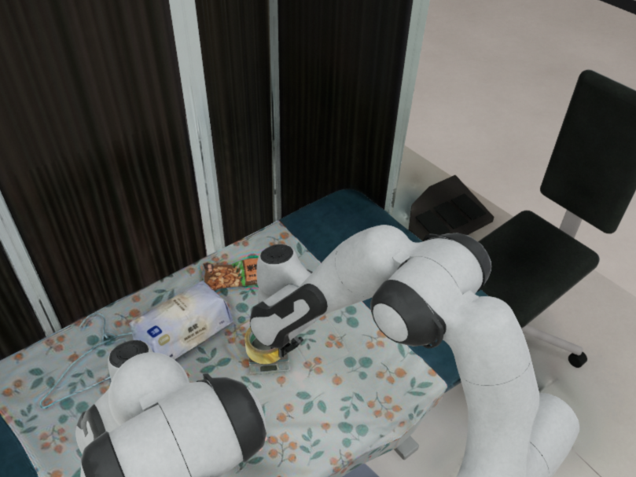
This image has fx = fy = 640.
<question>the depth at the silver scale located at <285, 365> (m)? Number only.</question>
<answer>1.56</answer>
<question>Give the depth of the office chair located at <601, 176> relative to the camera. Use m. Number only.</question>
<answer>2.08</answer>
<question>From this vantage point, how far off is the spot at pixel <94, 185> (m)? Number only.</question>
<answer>1.67</answer>
